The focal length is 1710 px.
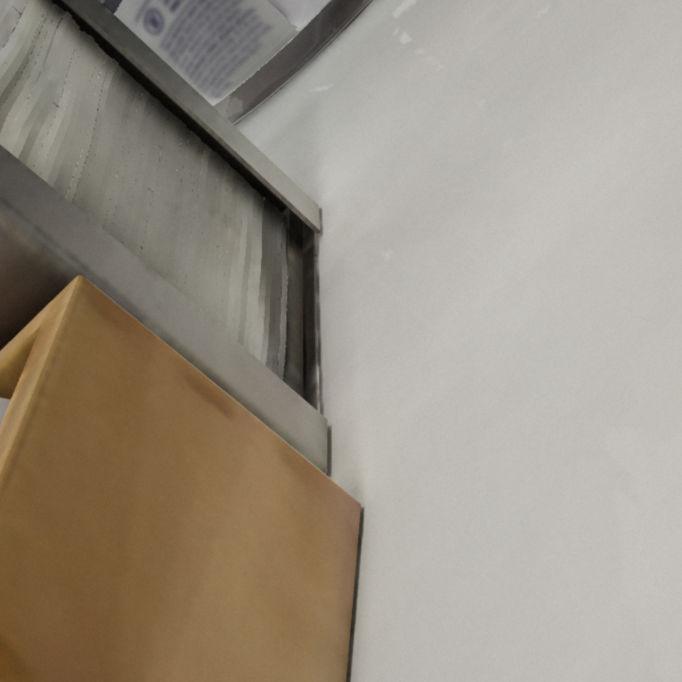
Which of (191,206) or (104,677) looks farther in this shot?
(191,206)

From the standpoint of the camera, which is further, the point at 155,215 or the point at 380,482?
the point at 155,215

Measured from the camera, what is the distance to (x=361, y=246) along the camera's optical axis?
1.252ft

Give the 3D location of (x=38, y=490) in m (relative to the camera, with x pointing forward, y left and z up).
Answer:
(0.222, 0.039, -0.020)

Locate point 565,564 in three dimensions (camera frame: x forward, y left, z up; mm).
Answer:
(222, -29, -29)

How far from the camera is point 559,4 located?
38.7 centimetres

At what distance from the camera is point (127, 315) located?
0.268 metres

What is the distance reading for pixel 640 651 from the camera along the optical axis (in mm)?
197

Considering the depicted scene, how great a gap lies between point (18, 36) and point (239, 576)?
0.530 feet

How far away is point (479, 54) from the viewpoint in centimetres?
41.1

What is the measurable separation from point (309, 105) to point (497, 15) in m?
0.107

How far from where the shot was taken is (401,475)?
11.09 inches

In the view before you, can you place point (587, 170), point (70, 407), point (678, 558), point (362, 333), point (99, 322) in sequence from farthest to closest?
point (362, 333) > point (587, 170) > point (99, 322) > point (70, 407) > point (678, 558)

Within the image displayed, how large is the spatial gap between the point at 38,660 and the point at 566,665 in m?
0.063

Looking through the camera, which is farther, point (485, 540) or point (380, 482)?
point (380, 482)

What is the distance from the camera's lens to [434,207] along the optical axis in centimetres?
36.0

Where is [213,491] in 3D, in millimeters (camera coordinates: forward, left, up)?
(253, 19, -22)

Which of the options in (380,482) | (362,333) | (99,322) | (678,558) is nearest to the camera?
(678,558)

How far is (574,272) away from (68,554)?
105mm

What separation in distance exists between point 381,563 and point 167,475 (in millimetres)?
39

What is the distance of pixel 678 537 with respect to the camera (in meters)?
0.206

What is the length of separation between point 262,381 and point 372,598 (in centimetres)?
6.4

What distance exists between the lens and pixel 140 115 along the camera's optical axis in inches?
15.30
